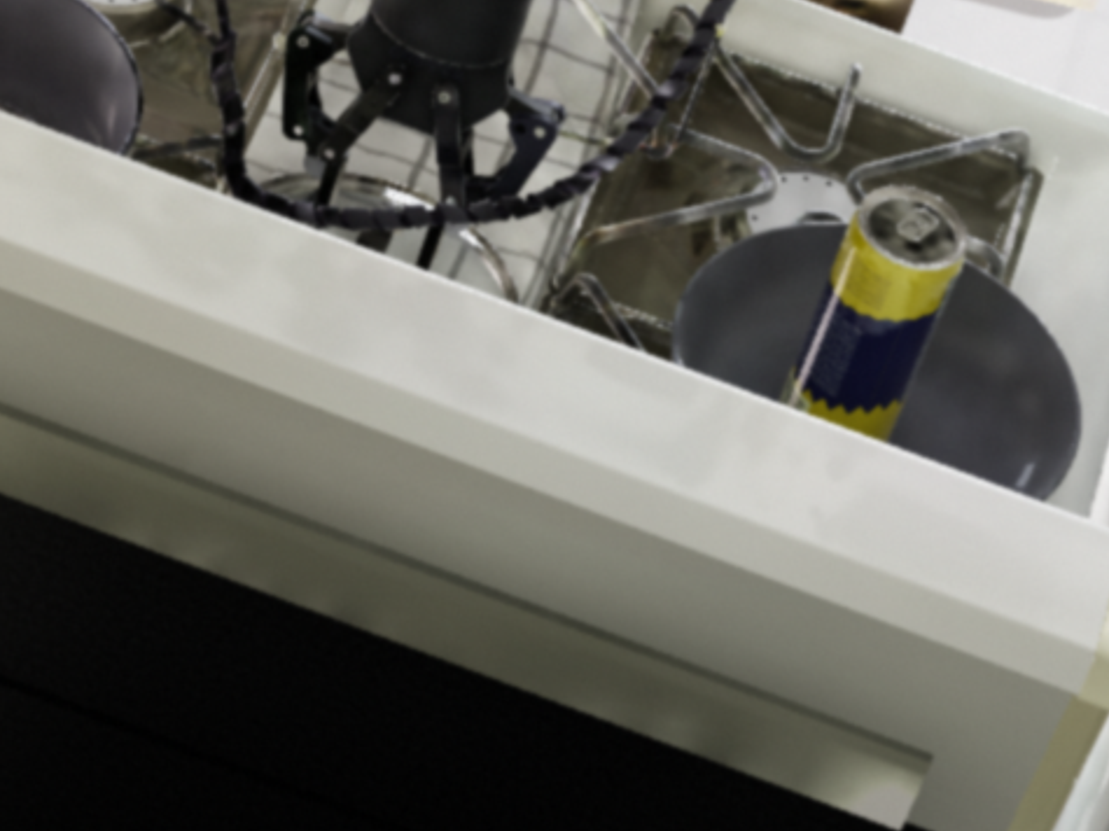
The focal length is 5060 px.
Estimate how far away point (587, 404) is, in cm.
212.9
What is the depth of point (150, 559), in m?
2.270
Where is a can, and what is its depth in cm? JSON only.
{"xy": [883, 353], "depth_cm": 240.3}
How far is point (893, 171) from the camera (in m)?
2.639
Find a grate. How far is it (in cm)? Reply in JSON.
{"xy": [727, 68], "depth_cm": 266.1}
